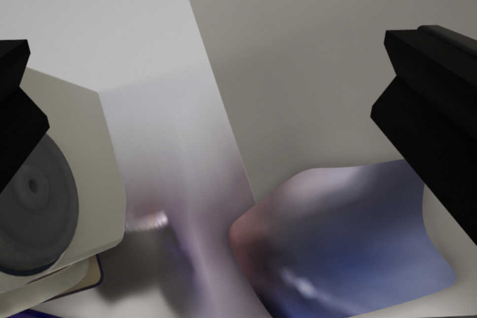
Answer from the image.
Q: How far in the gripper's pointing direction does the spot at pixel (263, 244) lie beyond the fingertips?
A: 5.6 in.
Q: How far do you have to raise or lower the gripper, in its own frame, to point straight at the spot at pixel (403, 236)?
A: 7.3 in down.
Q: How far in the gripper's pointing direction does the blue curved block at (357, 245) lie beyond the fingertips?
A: 4.8 in.
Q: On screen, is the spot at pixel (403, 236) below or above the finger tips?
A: Below.
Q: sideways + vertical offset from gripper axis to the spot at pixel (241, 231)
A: 1.0 in right and 8.0 in down.
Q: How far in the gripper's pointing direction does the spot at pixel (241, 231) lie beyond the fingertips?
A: 6.1 in.
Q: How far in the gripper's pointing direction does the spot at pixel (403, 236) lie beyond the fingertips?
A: 4.9 in.
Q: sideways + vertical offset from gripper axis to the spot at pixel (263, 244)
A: 1.7 in right and 8.2 in down.
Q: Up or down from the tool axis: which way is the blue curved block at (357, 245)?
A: Down.
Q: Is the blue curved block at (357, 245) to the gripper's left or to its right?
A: Right.
